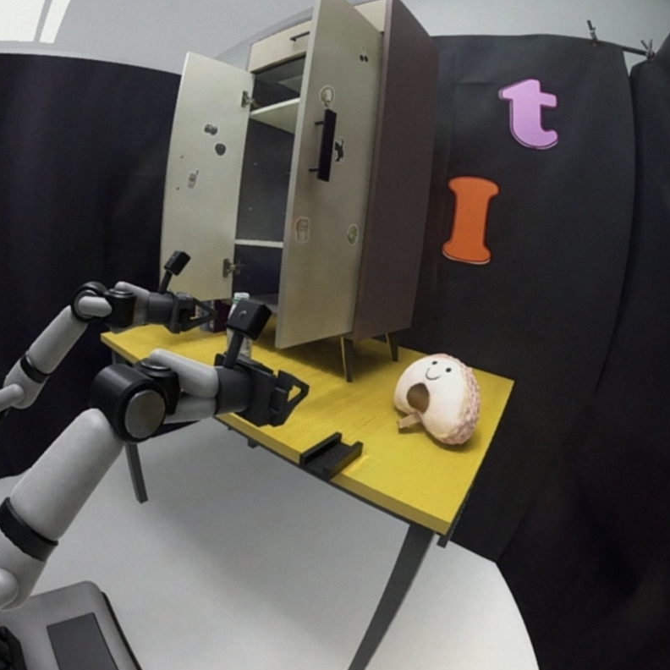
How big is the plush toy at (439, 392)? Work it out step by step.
True size ≈ 15.3 cm
Edges: (427, 430), (452, 357)
Size in pixels = √((452 − 427)² + (430 − 357)²) = 77 px
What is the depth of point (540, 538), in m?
0.92
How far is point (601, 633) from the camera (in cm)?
50.6
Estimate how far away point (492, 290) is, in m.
1.05
